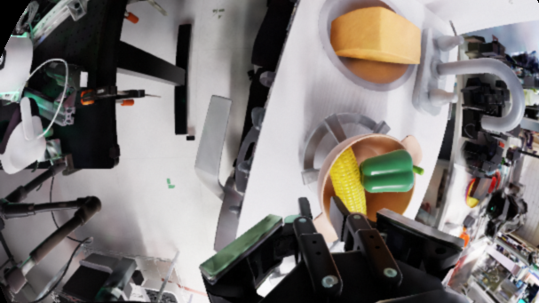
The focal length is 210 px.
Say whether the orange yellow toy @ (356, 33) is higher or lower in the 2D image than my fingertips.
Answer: higher
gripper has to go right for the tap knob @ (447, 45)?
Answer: yes
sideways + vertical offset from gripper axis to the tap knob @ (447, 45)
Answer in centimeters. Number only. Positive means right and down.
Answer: [22.4, -20.3]
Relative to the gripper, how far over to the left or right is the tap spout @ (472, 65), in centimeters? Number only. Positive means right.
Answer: 21.6
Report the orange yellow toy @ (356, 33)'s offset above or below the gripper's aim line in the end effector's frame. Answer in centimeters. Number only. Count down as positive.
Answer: -18.1
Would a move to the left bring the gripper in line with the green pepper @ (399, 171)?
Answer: no
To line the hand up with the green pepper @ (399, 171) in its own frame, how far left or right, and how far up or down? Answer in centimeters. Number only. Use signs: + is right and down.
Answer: [8.7, -2.4]
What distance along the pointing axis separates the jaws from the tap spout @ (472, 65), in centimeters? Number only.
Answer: 4.0
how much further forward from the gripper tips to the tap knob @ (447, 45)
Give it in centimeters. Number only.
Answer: 9.6
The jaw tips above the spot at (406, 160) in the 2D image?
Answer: no
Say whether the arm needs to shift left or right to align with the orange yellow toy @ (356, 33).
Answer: right
